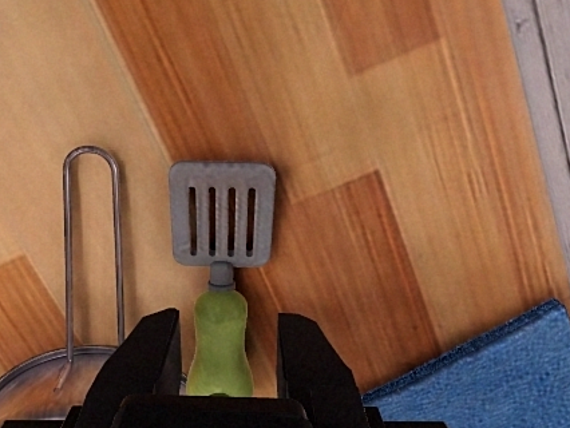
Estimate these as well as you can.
**farther from camera: the spot at (101, 339) or the spot at (44, 68)? Answer in a sentence.**
The spot at (101, 339) is more distant.

**At what distance from the camera does the spot at (165, 7) appear? Tell me briefly.**
12.7 centimeters from the camera.

**Is the spot at (139, 240) in excess of 7 centimeters from the lens?**
Yes

**For this image, determine the depth of the spot at (210, 98). Tell me briefly.**
13.7 centimeters, roughly.

**Find the depth of the spot at (26, 190). Tell me briefly.**
About 14.1 centimeters.

